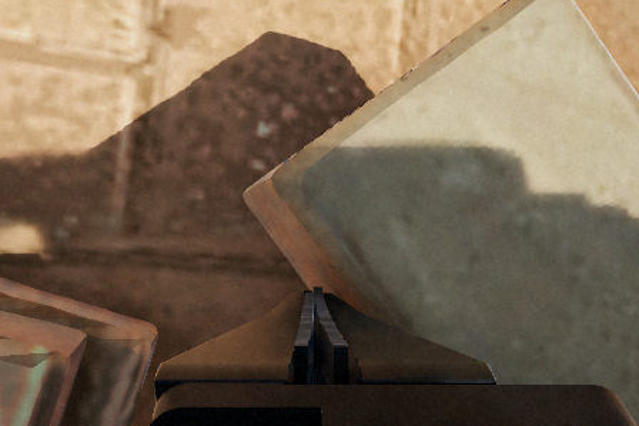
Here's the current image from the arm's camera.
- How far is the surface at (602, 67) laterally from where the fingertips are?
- 0.076 m right
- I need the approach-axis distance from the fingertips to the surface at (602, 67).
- approximately 0.022 m
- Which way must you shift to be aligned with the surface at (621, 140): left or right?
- right
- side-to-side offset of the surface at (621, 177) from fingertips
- 0.080 m right
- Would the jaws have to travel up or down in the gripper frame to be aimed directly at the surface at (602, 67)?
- up
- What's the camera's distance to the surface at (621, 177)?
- approximately 0.177 m
